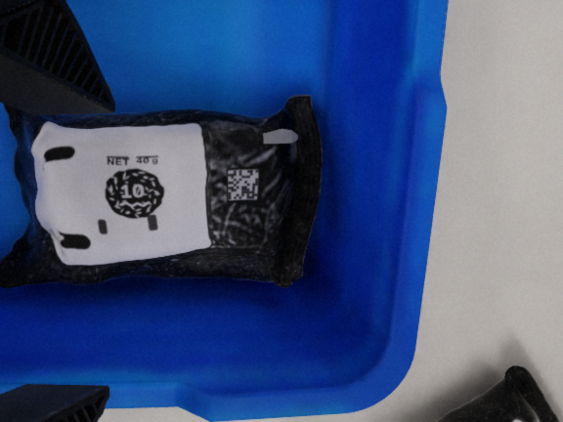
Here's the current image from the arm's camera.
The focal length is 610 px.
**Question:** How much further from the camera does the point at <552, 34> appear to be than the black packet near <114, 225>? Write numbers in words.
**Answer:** Forty-one millimetres

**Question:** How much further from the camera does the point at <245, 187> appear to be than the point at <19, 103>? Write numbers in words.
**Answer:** Seventy-one millimetres

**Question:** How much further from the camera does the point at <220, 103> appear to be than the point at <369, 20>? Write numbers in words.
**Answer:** Forty millimetres

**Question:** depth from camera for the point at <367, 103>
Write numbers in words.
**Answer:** Two hundred thirty-five millimetres

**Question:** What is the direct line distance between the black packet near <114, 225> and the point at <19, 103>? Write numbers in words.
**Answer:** Seventy-six millimetres

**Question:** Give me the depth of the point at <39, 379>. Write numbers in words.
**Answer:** Two hundred twenty millimetres

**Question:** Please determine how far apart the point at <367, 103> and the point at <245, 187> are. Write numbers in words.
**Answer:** Fifty-eight millimetres

